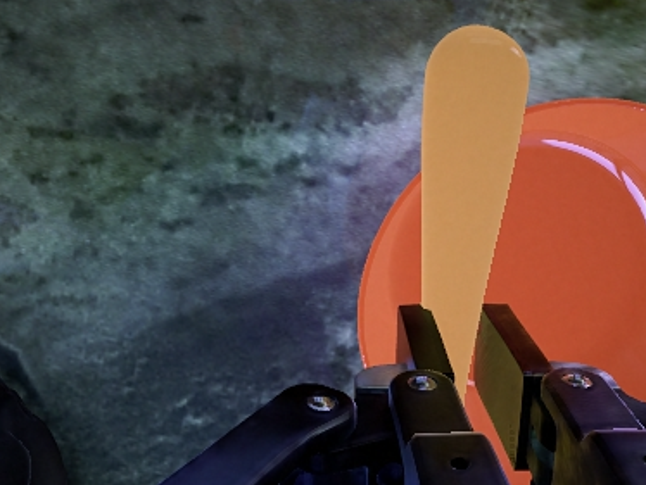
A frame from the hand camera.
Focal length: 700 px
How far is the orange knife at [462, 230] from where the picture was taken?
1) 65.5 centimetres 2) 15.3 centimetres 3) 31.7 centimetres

2

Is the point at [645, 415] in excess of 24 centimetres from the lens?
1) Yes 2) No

2

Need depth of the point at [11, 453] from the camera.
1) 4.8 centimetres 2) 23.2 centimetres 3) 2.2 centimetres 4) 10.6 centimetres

2

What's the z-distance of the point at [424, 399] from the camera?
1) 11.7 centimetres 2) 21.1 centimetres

1

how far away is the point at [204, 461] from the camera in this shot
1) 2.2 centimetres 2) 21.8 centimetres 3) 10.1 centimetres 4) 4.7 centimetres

3

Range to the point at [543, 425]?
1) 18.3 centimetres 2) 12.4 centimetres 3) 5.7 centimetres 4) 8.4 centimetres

2

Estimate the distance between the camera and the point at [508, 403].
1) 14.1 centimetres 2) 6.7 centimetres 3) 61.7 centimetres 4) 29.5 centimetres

1

